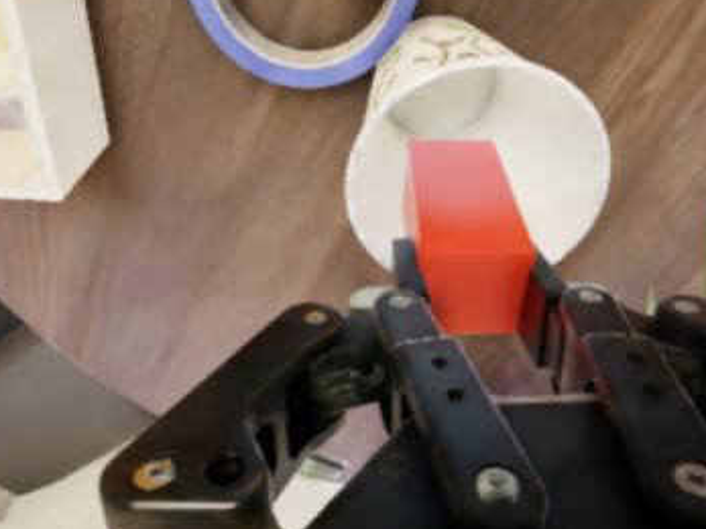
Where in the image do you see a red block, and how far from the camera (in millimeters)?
(475,249), 143 millimeters

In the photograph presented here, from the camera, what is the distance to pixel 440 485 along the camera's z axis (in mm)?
81

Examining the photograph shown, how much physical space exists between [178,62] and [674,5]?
236 mm

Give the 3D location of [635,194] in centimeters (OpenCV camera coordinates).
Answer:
(16.0, -4.0, 32.2)

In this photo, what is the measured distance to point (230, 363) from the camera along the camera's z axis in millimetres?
108

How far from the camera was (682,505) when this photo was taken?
0.233ft

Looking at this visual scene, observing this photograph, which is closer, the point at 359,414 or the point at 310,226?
the point at 310,226

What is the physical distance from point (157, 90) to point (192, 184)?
5.4 centimetres

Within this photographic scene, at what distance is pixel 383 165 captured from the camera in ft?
0.82

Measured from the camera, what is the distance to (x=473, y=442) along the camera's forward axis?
0.08 metres

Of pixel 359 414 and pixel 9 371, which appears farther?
pixel 9 371

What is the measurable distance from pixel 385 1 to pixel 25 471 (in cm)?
130.0

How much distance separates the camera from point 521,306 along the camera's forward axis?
0.15m

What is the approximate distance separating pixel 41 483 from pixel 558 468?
1.41 metres

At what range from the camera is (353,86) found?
0.28m

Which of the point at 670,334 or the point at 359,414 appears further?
the point at 359,414

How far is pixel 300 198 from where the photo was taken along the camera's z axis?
323mm

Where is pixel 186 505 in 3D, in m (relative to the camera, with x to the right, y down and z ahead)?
(-0.022, 0.031, 0.079)
